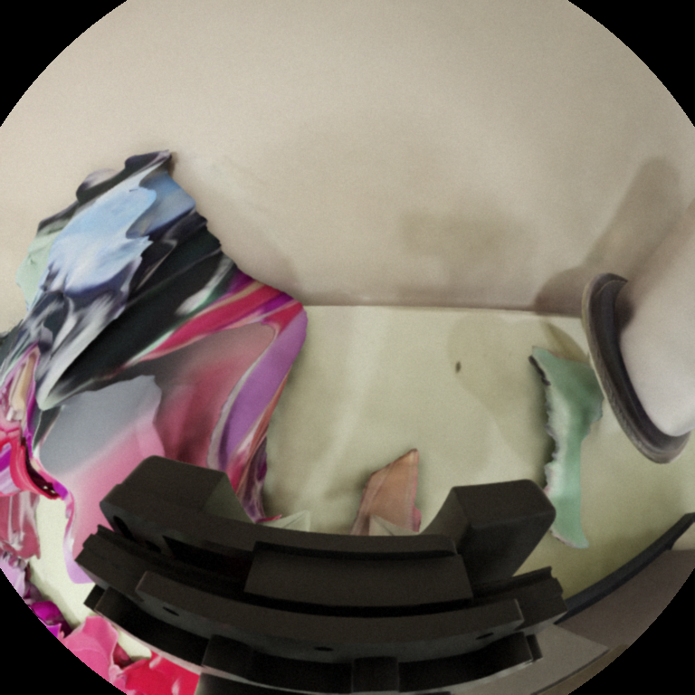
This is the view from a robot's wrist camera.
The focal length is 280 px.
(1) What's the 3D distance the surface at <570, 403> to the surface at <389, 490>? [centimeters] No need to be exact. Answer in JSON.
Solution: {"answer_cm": 14}
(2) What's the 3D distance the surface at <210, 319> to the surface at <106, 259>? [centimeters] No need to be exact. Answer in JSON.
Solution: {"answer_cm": 7}
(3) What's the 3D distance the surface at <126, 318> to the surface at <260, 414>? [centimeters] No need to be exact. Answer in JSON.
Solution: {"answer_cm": 9}
